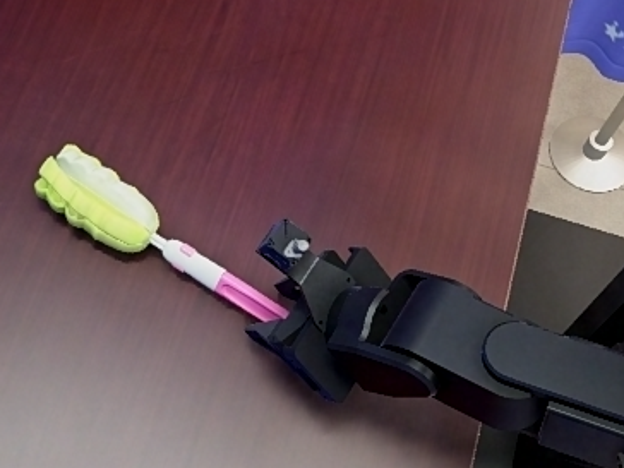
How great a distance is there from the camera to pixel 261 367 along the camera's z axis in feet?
2.859

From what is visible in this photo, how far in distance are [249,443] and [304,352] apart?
12.0 cm

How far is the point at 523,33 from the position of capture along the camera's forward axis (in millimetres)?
1042

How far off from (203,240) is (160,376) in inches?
4.87

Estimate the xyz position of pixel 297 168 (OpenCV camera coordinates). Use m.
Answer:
(-0.013, -0.057, 0.953)

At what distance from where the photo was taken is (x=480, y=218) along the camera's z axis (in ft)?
3.120

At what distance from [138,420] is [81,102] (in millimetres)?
295

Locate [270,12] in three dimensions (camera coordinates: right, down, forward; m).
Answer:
(-0.040, -0.208, 1.020)

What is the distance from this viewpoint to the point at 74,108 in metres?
0.954

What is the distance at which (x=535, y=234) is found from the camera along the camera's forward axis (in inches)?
59.24

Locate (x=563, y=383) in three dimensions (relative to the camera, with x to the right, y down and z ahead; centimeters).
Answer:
(15.6, 9.3, 67.2)

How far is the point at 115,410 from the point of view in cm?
84.4

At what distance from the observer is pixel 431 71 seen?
1012 mm

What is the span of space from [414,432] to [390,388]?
12.8 centimetres

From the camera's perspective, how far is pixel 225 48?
3.274ft

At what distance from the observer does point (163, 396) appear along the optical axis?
853mm

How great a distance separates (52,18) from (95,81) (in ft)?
0.259
